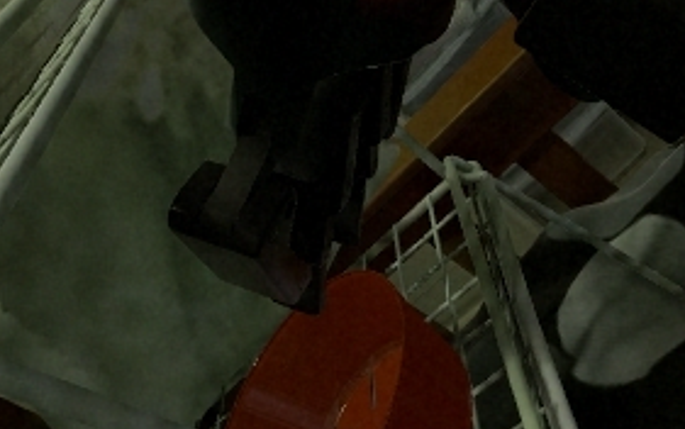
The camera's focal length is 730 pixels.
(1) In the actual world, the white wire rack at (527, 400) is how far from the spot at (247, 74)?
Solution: 13.4 centimetres.
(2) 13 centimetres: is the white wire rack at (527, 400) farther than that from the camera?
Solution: Yes.
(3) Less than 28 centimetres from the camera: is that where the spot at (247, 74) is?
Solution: Yes.
